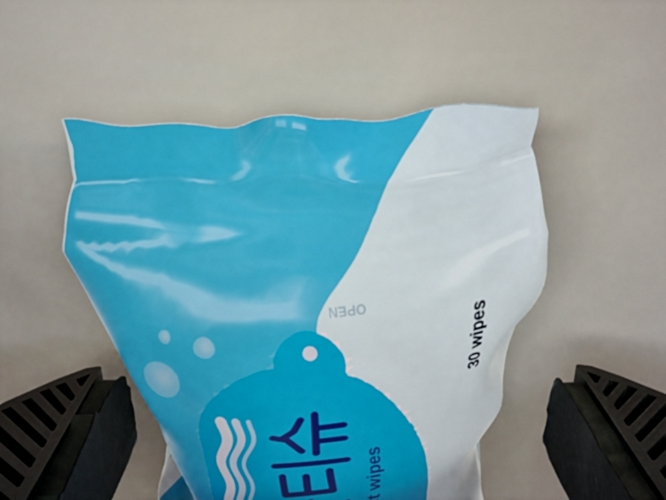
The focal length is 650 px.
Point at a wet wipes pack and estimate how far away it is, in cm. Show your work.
Location: (299, 247)
Opposite edges: (91, 303), (535, 301)
Size in the image = sqrt((535 - 91)**2 + (303 - 301)**2) = 444 px
Physical size ~ 7.6 cm
Distance from the camera = focal length * physical size / size in the image = 650 * 7.6 / 444 = 11.1 cm
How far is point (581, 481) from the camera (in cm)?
13.0
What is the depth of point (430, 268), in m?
0.108
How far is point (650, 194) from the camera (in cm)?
15.4
